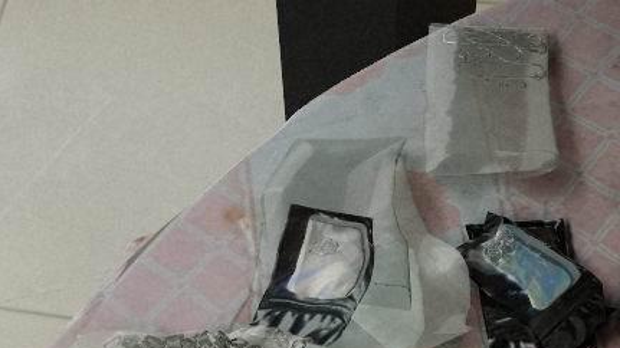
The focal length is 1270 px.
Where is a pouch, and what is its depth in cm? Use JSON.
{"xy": [553, 298], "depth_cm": 73.3}
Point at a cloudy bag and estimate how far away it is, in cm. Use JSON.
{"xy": [438, 282], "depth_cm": 75.7}
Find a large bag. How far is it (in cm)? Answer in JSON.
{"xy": [358, 177], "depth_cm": 79.3}
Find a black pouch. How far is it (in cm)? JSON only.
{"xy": [297, 304], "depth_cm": 75.3}
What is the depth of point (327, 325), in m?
0.736
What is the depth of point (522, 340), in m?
0.730
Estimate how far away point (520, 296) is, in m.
0.739
